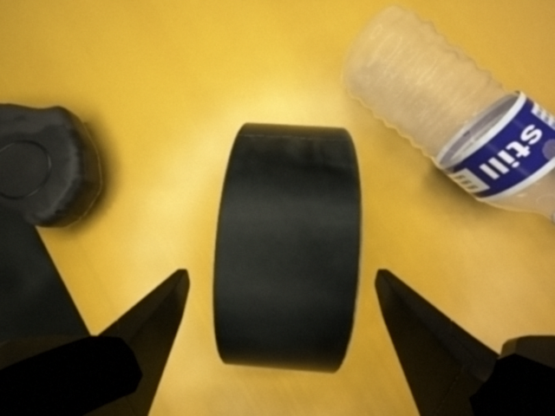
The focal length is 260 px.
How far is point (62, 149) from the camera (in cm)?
19.2
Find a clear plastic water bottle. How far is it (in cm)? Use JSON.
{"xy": [376, 64], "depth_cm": 16.7}
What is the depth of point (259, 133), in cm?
11.1
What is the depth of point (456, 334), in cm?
8.2
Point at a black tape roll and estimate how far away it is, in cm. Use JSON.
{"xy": [261, 268], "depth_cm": 8.8}
